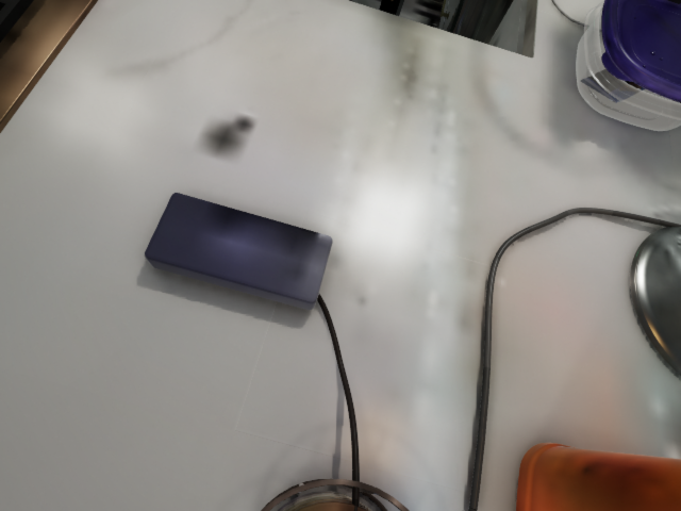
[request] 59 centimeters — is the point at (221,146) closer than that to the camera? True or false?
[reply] True
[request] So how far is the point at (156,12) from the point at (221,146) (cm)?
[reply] 19.1
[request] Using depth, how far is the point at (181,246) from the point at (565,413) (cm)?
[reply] 35.8
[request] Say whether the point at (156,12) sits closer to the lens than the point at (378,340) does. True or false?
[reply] False
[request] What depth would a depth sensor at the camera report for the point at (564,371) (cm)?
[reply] 37.0
